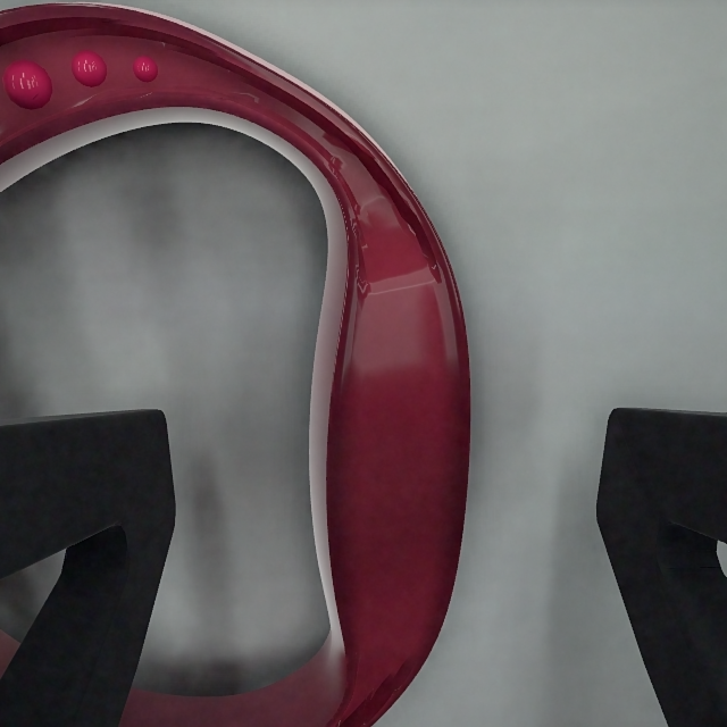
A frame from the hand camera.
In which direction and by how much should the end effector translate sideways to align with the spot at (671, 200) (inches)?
1.4 to the right
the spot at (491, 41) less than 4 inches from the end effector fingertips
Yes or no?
yes
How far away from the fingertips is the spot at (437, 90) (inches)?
1.7
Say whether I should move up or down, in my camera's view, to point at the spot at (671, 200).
up
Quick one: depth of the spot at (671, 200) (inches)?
3.2
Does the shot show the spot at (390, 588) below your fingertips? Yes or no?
yes
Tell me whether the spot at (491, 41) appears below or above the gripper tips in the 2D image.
above
